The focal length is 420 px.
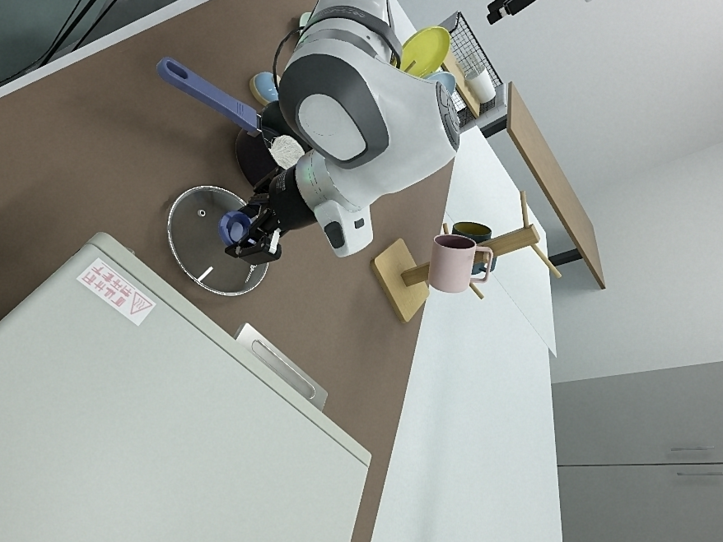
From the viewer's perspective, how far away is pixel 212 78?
0.73 metres

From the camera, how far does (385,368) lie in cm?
85.6

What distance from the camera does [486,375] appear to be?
119.0 cm

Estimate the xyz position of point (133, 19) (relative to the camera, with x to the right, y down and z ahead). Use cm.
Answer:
(-63.0, -69.8, 111.2)

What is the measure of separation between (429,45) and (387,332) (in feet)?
2.60

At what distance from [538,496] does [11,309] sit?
1.29 metres

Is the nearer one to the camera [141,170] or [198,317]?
[198,317]

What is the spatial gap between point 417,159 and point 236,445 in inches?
11.85

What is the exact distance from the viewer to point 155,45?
651 mm

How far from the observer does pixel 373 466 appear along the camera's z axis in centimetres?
74.6

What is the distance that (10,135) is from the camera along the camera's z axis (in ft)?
1.50

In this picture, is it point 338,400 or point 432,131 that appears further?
point 338,400

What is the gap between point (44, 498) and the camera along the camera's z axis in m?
0.25

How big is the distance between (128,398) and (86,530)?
0.261 feet

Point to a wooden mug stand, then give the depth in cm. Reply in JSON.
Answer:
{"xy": [389, 267], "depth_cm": 95.2}

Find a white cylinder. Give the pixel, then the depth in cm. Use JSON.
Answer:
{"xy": [484, 85], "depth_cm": 139.1}

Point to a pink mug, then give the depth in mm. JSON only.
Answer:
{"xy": [445, 252], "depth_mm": 813}

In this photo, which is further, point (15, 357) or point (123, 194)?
point (123, 194)

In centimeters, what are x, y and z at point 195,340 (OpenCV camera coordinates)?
(-14.0, 5.8, 35.0)

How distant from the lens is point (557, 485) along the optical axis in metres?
1.32
